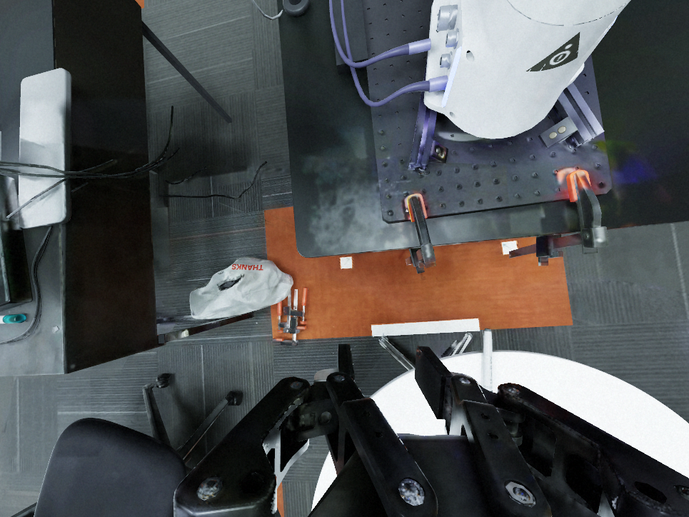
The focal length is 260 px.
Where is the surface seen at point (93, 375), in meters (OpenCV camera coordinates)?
(-1.290, 0.605, 1.306)

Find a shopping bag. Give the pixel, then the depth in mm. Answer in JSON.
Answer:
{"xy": [255, 290], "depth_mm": 1011}

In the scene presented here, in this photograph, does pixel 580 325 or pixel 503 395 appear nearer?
pixel 503 395

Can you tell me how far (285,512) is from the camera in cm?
111.7

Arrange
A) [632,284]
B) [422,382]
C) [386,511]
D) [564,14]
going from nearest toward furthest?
[386,511], [422,382], [564,14], [632,284]

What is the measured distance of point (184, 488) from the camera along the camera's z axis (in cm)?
6.1

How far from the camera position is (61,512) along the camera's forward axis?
0.757 m

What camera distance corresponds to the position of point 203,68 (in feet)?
4.452

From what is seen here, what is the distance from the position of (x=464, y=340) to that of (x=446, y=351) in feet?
0.289

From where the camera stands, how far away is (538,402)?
10.5 cm

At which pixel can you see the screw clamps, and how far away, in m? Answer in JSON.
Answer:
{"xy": [293, 327], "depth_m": 1.114}

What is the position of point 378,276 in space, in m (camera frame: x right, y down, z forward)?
(0.141, 0.080, 1.145)

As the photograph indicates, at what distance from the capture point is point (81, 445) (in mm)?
782

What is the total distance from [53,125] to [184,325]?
3.211ft

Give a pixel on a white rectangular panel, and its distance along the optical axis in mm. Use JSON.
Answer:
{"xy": [41, 110], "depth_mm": 512}

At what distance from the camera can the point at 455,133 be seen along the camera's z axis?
0.399m

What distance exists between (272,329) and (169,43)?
1.592 metres

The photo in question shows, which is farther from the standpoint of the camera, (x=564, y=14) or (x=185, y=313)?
(x=185, y=313)

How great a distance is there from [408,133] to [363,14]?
212 millimetres

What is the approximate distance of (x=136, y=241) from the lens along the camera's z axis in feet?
2.171
